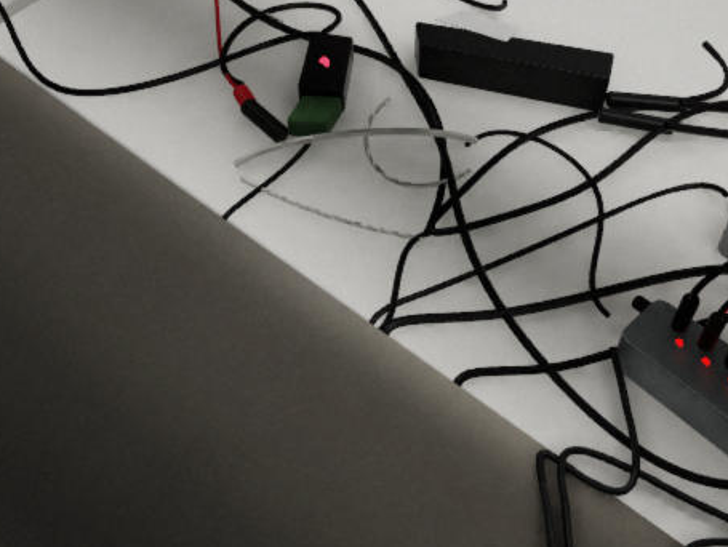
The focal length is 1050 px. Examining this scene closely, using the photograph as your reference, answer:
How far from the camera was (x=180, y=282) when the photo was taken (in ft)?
1.923

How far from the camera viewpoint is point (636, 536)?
494 mm

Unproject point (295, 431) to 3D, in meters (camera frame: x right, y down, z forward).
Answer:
(-0.035, 0.079, 0.530)

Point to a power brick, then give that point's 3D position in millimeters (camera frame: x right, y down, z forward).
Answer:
(480,53), at (74, -139, 658)

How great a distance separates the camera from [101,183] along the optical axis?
0.630m

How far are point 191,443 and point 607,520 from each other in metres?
0.207

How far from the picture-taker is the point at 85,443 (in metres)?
0.529

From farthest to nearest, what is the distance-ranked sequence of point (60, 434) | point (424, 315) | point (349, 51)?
point (349, 51)
point (424, 315)
point (60, 434)

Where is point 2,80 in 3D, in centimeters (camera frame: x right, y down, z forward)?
(-23.4, -12.5, 68.4)

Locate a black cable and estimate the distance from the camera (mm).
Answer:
(693,501), 500 mm

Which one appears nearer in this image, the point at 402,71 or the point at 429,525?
the point at 429,525

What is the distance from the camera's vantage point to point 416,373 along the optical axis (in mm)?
549

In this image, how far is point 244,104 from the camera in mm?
660

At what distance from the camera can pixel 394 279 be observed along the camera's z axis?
0.592 metres

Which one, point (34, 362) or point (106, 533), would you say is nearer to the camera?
point (106, 533)

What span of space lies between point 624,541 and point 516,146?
26.0 cm

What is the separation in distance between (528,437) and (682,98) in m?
0.258

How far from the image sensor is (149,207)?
24.35 inches

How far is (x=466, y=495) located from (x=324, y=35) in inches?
12.82
